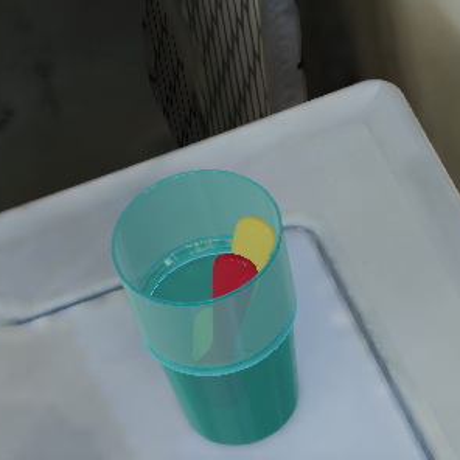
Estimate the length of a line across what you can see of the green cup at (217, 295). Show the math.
Actual size ≈ 15.3 cm
Opposite edges: (174, 175), (268, 436)
Size in pixels = sqrt((268 - 174)^2 + (436 - 175)^2) = 277 px
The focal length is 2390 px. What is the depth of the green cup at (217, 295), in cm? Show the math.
Distance from the camera = focal length * actual size / size in pixels = 2390 * 15.3 / 277 = 132.0 cm
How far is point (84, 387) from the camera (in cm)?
131.3
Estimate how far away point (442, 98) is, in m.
1.605
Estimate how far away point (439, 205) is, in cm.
136.0
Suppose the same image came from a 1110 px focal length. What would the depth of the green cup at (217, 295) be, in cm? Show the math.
Distance from the camera = focal length * actual size / size in pixels = 1110 * 15.3 / 277 = 61.3 cm
